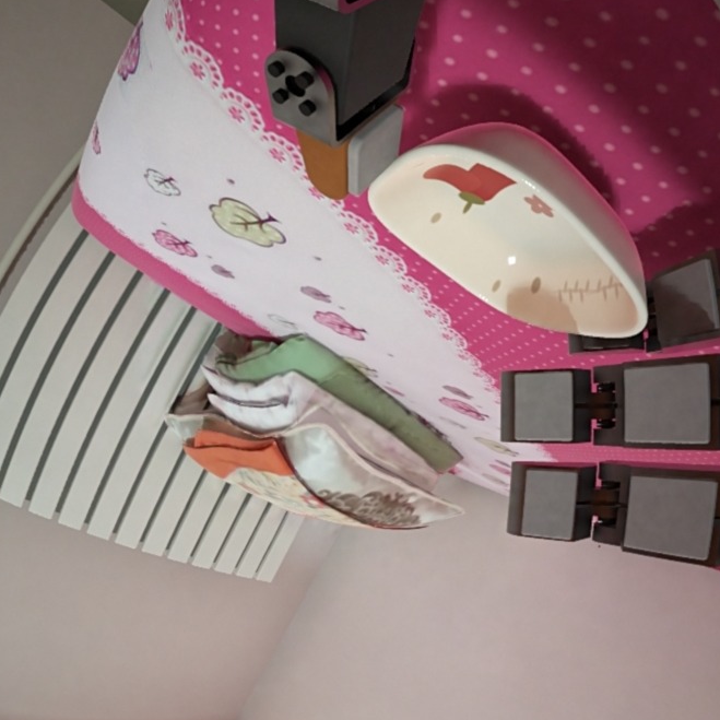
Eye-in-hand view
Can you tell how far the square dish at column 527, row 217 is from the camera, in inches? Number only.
6.6
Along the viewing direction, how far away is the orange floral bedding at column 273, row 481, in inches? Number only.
28.2
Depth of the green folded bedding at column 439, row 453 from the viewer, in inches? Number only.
38.2
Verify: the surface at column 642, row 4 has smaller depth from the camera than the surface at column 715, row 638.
yes
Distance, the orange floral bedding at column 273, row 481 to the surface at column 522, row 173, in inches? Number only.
27.6
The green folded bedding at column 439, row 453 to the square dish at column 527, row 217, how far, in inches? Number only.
33.8
